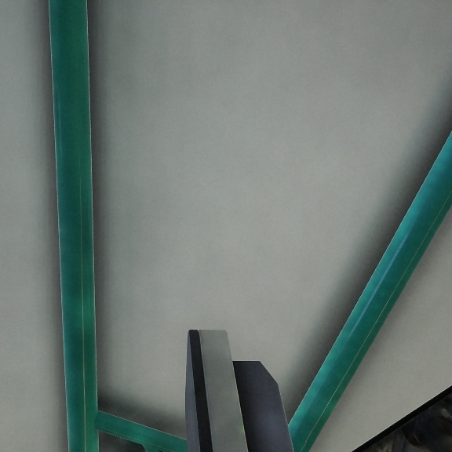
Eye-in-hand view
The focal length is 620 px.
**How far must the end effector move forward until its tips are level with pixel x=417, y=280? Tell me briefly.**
Pixel x=417, y=280: 46 mm.

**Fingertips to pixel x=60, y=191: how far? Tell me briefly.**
The gap is 47 mm.

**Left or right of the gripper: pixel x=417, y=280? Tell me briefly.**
Going by the photo, right.

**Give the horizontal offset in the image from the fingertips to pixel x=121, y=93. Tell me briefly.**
6 mm right, approximately.

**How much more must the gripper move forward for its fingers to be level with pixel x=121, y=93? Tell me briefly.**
61 mm ahead.

